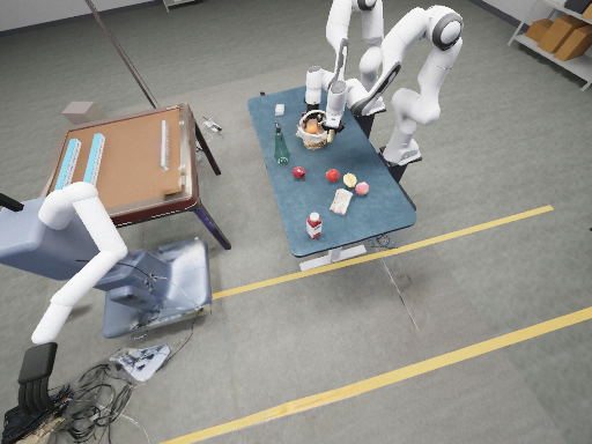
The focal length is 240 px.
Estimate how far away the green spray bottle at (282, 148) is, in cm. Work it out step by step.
Physical size ≈ 19.5 cm
Edges: (282, 134), (282, 165)
Size in pixels = 165 − 134 = 31 px
Depth = focal length × physical size / size in pixels = 240 × 19.5 / 31 = 151.0 cm
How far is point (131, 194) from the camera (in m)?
1.476
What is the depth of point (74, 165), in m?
1.624
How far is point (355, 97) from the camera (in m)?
1.089
